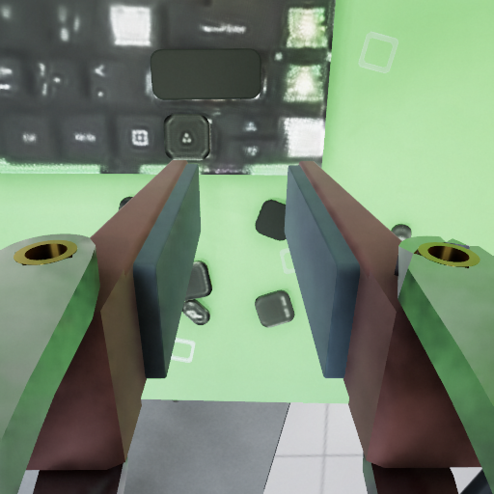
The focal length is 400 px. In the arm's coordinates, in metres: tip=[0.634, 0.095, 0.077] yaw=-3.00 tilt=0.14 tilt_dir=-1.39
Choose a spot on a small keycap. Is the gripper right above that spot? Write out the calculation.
Small keycap: at (270, 310)
Spot straight below the gripper: (242, 177)
Offset right in the image ~ 0.013 m
Offset up in the image ~ -0.057 m
Image right, in the arm's axes = (cos(yaw), sin(yaw)) = (cos(-3.00), sin(-3.00)) = (-0.990, -0.141)
Image up, in the arm's axes = (-sin(yaw), cos(yaw)) = (0.141, -0.990)
Move = offset right * image right + offset up * image up = 0.013 * (-0.990, -0.141) + (-0.057) * (0.141, -0.990) = (-0.021, 0.055) m
Goal = tip + move = (0.634, 0.095) + (-0.021, 0.055) = (0.613, 0.150) m
Distance to move = sqrt((-0.021)**2 + 0.055**2) = 0.059 m
Lined up (within 0.02 m)? 0.059 >= 0.02, so no
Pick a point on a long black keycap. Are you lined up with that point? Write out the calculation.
Long black keycap: at (214, 67)
Spot straight below the gripper: (242, 177)
Offset right in the image ~ -0.010 m
Offset up in the image ~ 0.040 m
Image right, in the arm's axes = (cos(yaw), sin(yaw)) = (cos(-3.00), sin(-3.00)) = (-0.990, -0.141)
Image up, in the arm's axes = (-sin(yaw), cos(yaw)) = (0.141, -0.990)
Move = offset right * image right + offset up * image up = -0.010 * (-0.990, -0.141) + 0.040 * (0.141, -0.990) = (0.016, -0.038) m
Goal = tip + move = (0.634, 0.095) + (0.016, -0.038) = (0.650, 0.057) m
Distance to move = sqrt(0.016**2 + (-0.038)**2) = 0.041 m
Lined up (within 0.02 m)? 0.041 >= 0.02, so no
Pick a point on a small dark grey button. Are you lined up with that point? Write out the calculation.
Small dark grey button: at (193, 315)
Spot straight below the gripper: (242, 177)
Offset right in the image ~ -0.021 m
Offset up in the image ~ -0.060 m
Image right, in the arm's axes = (cos(yaw), sin(yaw)) = (cos(-3.00), sin(-3.00)) = (-0.990, -0.141)
Image up, in the arm's axes = (-sin(yaw), cos(yaw)) = (0.141, -0.990)
Move = offset right * image right + offset up * image up = -0.021 * (-0.990, -0.141) + (-0.060) * (0.141, -0.990) = (0.012, 0.062) m
Goal = tip + move = (0.634, 0.095) + (0.012, 0.062) = (0.646, 0.157) m
Distance to move = sqrt(0.012**2 + 0.062**2) = 0.063 m
Lined up (within 0.02 m)? 0.063 >= 0.02, so no
